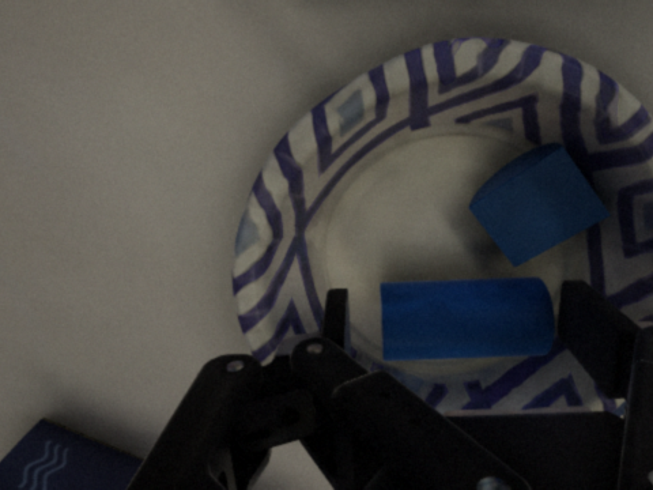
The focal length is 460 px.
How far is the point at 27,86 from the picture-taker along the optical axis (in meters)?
0.18

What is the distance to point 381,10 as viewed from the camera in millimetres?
158

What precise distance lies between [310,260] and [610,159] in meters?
0.11

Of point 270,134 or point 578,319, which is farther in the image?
point 270,134

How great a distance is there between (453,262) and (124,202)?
0.427ft

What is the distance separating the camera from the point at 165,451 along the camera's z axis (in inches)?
3.34

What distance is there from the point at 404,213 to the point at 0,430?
0.21 m

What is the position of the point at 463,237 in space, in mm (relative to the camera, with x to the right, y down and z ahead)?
(54, -3, 178)

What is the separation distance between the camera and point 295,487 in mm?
224

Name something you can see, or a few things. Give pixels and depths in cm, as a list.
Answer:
- blue block [423, 330]: 15.9 cm

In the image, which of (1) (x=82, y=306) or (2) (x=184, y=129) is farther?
(1) (x=82, y=306)

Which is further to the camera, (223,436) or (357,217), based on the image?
(357,217)

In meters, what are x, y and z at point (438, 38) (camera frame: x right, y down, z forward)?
(0.039, -0.072, 0.159)

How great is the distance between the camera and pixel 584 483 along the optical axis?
0.07 metres

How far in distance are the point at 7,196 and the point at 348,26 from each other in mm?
145

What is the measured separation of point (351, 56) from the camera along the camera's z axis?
0.16m

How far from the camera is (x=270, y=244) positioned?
14.9 cm

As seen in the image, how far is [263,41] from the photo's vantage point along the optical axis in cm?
16.5
